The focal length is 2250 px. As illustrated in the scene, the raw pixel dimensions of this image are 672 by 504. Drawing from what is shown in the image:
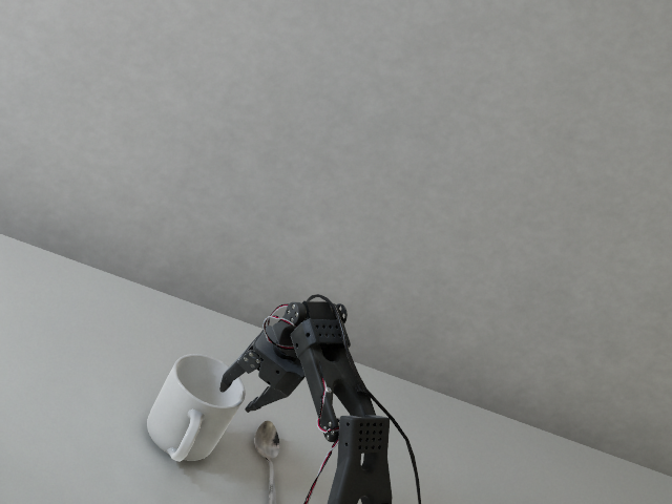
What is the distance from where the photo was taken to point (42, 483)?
234.2 cm

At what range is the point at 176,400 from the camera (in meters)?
2.432

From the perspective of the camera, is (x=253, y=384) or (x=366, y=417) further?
(x=253, y=384)

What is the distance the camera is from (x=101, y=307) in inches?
103.22

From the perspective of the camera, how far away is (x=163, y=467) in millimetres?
2449

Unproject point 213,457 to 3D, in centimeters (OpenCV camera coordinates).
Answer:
(-13.6, 22.8, 250.2)

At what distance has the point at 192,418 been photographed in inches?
95.11

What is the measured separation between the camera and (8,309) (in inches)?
100.04

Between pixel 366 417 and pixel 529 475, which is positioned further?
pixel 529 475

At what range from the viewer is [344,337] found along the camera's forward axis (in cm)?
232.1

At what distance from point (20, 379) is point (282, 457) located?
0.316 metres

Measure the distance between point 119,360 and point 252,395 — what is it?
16.8cm

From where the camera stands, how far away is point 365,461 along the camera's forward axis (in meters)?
2.280

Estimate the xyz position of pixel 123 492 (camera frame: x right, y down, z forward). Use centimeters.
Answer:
(-22.5, 25.5, 238.7)

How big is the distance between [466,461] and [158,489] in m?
0.457

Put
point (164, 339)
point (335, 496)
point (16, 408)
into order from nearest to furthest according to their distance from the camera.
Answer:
1. point (335, 496)
2. point (16, 408)
3. point (164, 339)

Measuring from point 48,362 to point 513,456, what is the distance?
2.011 ft

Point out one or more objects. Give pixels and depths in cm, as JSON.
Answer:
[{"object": "white mug", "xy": [200, 414], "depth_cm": 242.5}, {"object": "silver spoon", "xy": [265, 435], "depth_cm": 256.1}]
